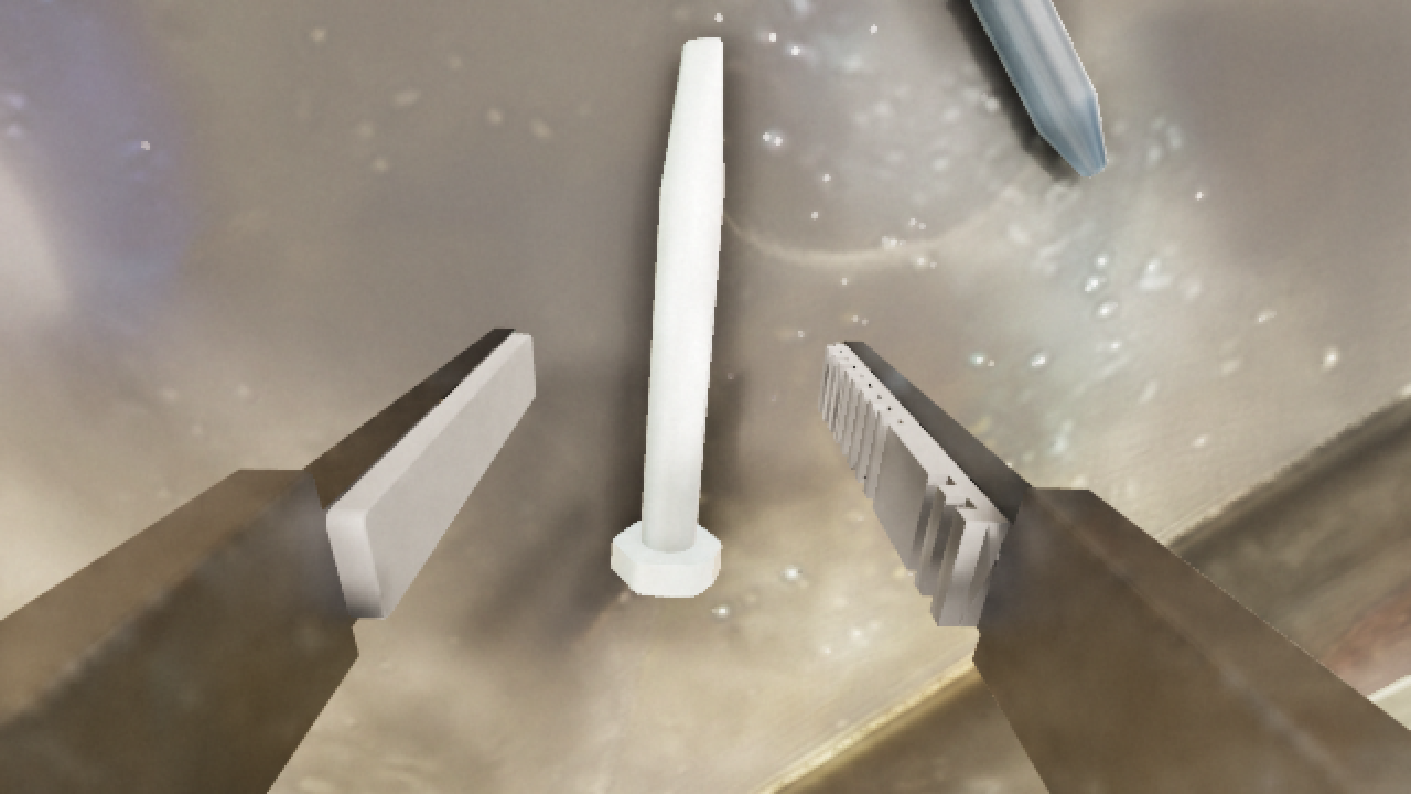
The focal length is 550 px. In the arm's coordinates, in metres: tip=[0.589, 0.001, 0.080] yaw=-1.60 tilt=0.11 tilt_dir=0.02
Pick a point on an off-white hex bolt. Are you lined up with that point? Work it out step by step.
Off-white hex bolt: at (677, 376)
Going straight down, the gripper lands at: (682, 322)
Offset right in the image ≈ -0.001 m
Offset up in the image ≈ -0.015 m
Image right, in the arm's axes = (cos(yaw), sin(yaw)) = (cos(-1.60), sin(-1.60)) = (-0.029, -1.000)
Image up, in the arm's axes = (-sin(yaw), cos(yaw)) = (1.000, -0.029)
Move = offset right × image right + offset up × image up = -0.001 × (-0.029, -1.000) + (-0.015) × (1.000, -0.029) = (-0.015, 0.001) m
Target = tip + move = (0.589, 0.001) + (-0.015, 0.001) = (0.574, 0.002) m
Distance to move = √((-0.015)² + 0.001²) = 0.015 m
Lined up (within 0.02 m)? 0.015 < 0.02, so yes
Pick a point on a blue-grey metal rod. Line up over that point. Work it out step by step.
Blue-grey metal rod: at (1035, 69)
Going straight down, the gripper lands at: (682, 322)
Offset right in the image ≈ 0.090 m
Offset up in the image ≈ 0.070 m
Image right, in the arm's axes = (cos(yaw), sin(yaw)) = (cos(-1.60), sin(-1.60)) = (-0.029, -1.000)
Image up, in the arm's axes = (-sin(yaw), cos(yaw)) = (1.000, -0.029)
Move = offset right × image right + offset up × image up = 0.090 × (-0.029, -1.000) + 0.070 × (1.000, -0.029) = (0.067, -0.092) m
Target = tip + move = (0.589, 0.001) + (0.067, -0.092) = (0.656, -0.091) m
Distance to move = √(0.067² + (-0.092)²) = 0.114 m
Lined up already (within 0.02 m)? 0.114 ≥ 0.02, so no
